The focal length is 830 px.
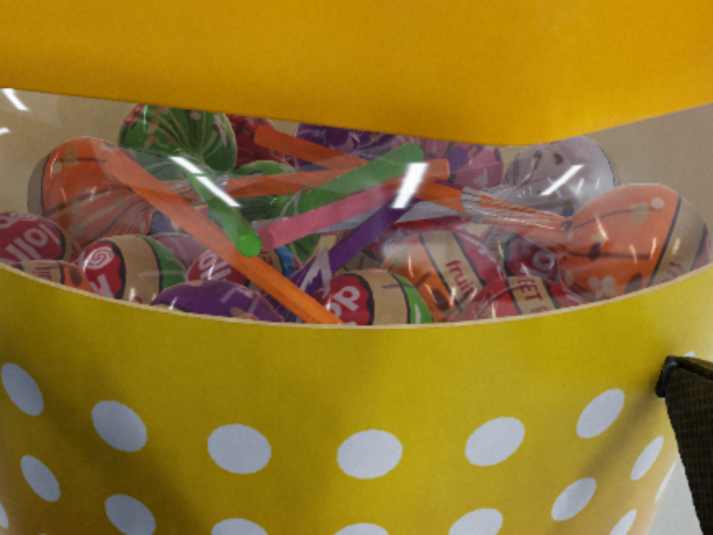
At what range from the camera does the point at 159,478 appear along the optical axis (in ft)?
0.33

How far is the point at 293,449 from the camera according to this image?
0.310 feet

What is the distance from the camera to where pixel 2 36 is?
3.04 inches

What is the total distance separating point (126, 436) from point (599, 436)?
5.9 centimetres

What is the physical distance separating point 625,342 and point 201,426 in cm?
5.1

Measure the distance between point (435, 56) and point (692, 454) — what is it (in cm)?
5.9

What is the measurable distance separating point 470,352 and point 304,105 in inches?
1.28

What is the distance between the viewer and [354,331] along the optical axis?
86 millimetres

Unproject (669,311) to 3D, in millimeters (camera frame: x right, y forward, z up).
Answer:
(37, 101, -5)

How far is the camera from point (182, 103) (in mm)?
77

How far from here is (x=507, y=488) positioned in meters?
0.10

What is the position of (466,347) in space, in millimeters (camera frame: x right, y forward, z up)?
(12, 90, -9)

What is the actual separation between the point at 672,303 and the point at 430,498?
37 mm

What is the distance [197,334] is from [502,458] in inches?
1.59

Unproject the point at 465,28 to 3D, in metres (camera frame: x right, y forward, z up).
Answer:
(0.009, 0.070, 0.019)

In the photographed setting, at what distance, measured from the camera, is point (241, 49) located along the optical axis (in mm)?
74

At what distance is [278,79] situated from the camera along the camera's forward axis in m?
0.07

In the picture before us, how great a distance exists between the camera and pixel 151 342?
0.09 metres
